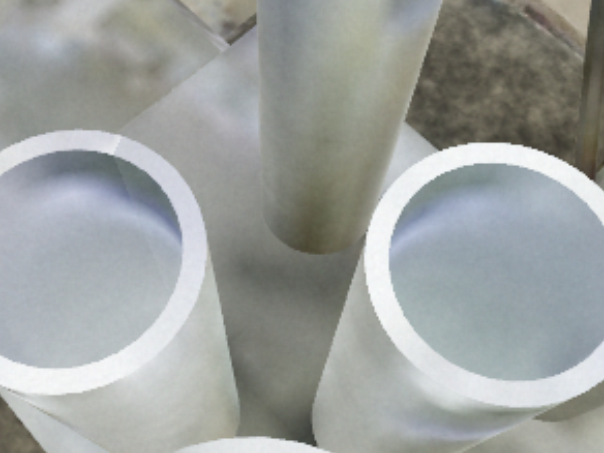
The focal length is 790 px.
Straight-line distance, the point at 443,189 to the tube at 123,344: 137 millimeters.
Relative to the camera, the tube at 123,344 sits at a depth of 245 millimeters.
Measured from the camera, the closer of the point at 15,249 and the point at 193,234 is the point at 193,234.
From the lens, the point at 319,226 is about 279 millimeters away.
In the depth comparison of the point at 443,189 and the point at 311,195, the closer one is the point at 443,189.
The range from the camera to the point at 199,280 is 126 millimeters.
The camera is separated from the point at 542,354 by 163 millimeters.
